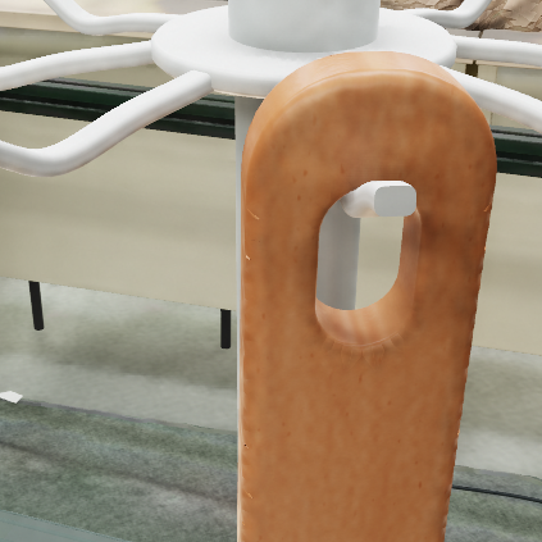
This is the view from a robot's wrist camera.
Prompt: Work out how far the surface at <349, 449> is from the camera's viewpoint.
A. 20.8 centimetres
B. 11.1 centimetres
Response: B

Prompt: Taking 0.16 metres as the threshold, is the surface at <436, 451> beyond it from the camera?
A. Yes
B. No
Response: B

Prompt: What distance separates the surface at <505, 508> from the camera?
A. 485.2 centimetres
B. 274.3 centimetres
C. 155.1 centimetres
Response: C

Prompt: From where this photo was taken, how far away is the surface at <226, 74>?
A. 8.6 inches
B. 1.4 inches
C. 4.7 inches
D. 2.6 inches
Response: C

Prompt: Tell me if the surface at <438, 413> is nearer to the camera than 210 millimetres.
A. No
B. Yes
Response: B

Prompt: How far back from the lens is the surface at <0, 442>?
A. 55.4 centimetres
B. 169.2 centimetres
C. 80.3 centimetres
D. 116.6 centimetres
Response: B

